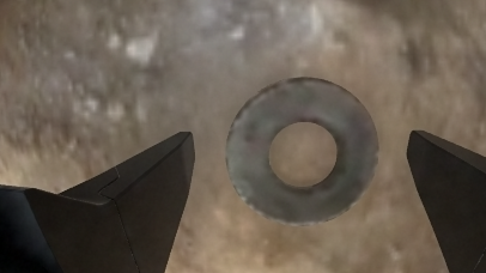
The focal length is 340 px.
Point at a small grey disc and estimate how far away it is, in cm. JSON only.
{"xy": [352, 182], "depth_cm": 12.0}
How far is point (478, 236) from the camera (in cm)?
6.8
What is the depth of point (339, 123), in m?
0.116
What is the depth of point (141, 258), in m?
0.073
